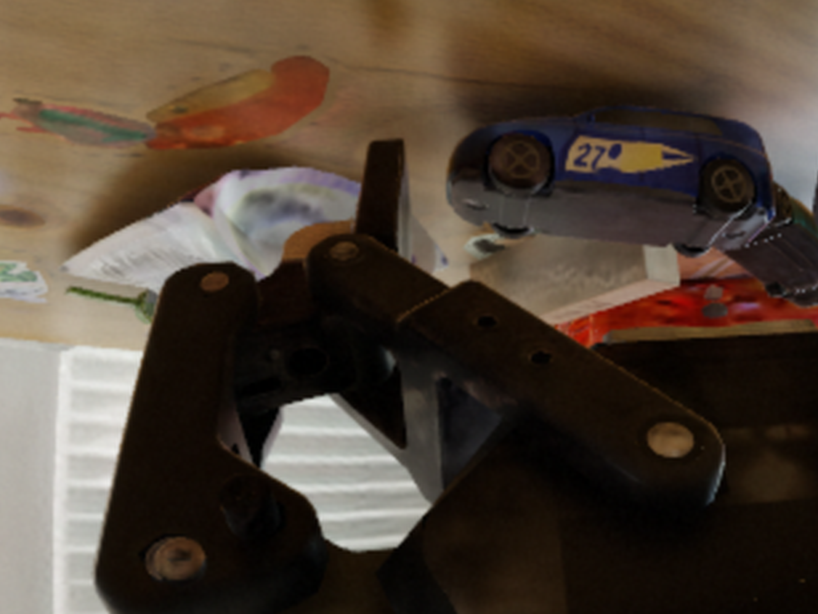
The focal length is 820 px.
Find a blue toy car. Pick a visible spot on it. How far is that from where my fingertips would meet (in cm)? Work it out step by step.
Where the fingertips would meet: at (611, 146), depth ≈ 17.1 cm
Blue toy car: at (644, 160), depth ≈ 15.5 cm
Ahead = object depth - fingertip depth = 15.5 - 17.1 = -1.6 cm
Right of the fingertips ≈ 0.3 cm
Down from the fingertips ≈ 0.5 cm
Total distance = √(ahead² + right² + down²) = √((-1.6)² + 0.3² + 0.5²) = 1.7 cm
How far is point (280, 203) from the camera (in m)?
0.190
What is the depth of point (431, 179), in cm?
20.3
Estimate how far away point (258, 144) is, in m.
0.178
